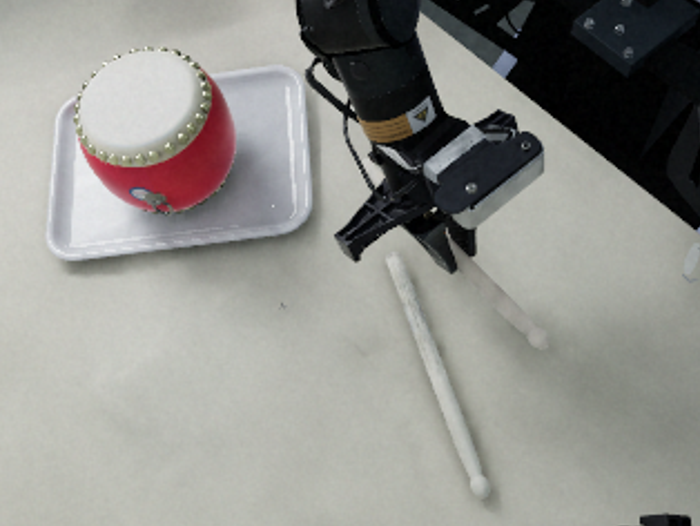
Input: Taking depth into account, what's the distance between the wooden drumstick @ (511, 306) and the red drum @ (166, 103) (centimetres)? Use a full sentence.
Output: Going straight from the wooden drumstick @ (511, 306) to the red drum @ (166, 103) covers 33.8cm.
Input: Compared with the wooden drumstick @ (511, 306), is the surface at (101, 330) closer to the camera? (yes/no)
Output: No
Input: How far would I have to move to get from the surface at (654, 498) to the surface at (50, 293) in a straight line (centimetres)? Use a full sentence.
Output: In the real scene, the surface at (654, 498) and the surface at (50, 293) are separated by 56.4cm, point to point.
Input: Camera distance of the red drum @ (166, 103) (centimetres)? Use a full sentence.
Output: Along the camera's viewing axis, the red drum @ (166, 103) is 65.9cm out.
